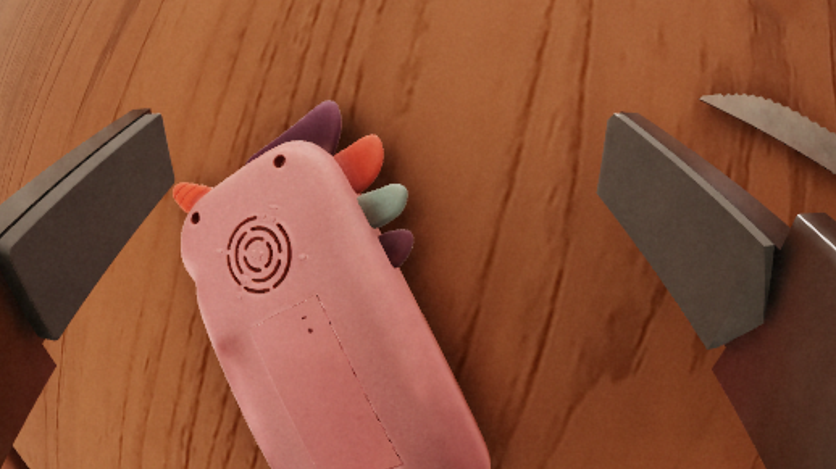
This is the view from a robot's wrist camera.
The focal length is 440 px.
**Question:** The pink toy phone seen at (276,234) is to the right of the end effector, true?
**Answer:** no

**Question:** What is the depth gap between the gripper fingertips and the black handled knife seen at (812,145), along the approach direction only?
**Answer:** Around 2.6 centimetres forward.

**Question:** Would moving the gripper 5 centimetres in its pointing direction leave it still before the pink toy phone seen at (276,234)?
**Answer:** no

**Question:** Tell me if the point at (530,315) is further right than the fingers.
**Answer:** yes

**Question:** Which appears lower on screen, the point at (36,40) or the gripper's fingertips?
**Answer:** In the picture, the gripper's fingertips appear lower than the point at (36,40).

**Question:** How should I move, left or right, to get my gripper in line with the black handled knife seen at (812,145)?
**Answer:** Right, I think.

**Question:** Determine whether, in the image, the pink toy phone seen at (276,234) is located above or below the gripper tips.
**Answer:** In the image, the pink toy phone seen at (276,234) is below the gripper tips.

